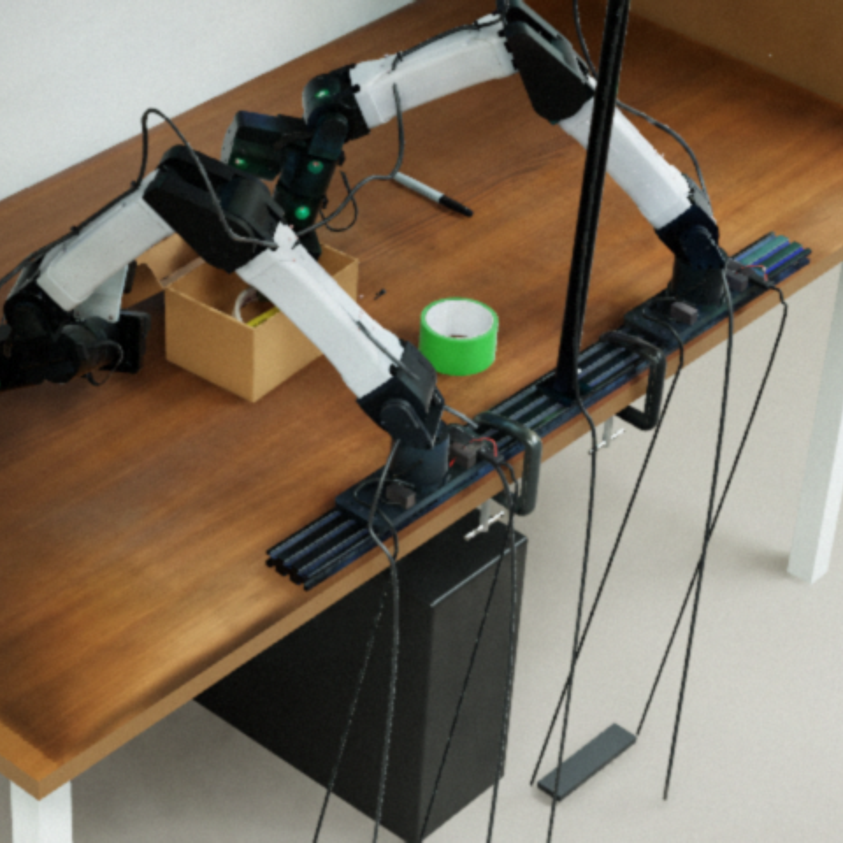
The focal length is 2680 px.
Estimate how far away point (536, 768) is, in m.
3.566
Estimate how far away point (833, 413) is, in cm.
379.8
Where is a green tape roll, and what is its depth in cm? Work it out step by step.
Pixel: (462, 320)
Opposite edges: (419, 333), (496, 340)
Apparent size = √((496 − 419)² + (340 − 333)²) = 77 px
True size ≈ 8.9 cm
Distance = focal length × true size ÷ apparent size = 2680 × 8.9 ÷ 77 = 309.8 cm
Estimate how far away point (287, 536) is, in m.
2.860
